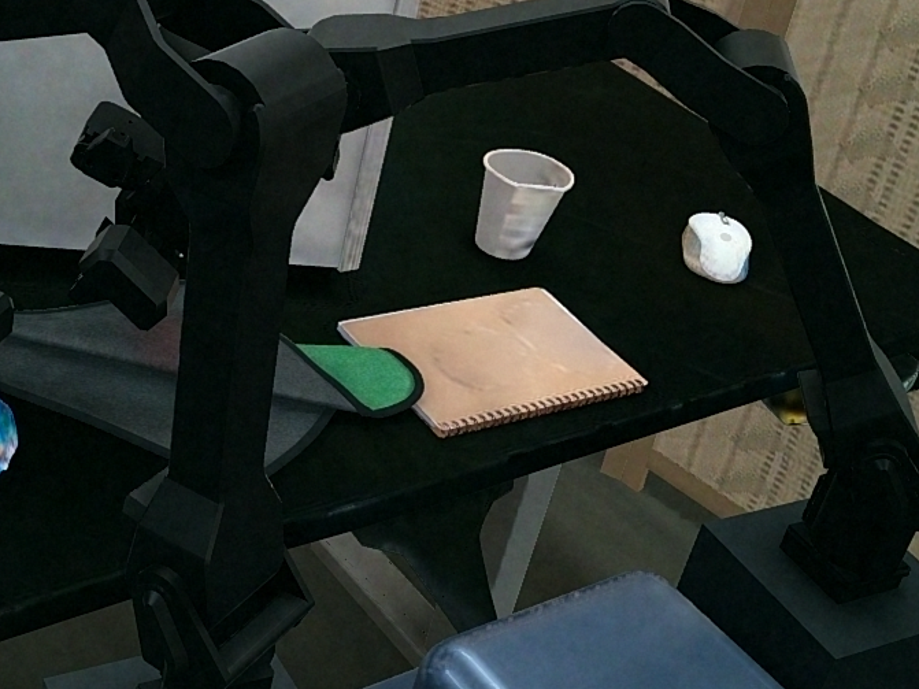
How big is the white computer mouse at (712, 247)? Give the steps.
Physical size ≈ 6.1 cm
Edge pixels: (682, 247), (750, 247)
Size in the image = 750 - 682 = 68 px
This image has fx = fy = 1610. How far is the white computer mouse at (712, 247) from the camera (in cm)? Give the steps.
Depth = focal length * physical size / size in the image = 1610 * 6.1 / 68 = 144.4 cm
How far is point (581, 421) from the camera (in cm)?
123.8
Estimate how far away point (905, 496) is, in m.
1.050
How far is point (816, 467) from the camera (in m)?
2.207
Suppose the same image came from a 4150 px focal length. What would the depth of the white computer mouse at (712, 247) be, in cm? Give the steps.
Depth = focal length * physical size / size in the image = 4150 * 6.1 / 68 = 372.3 cm
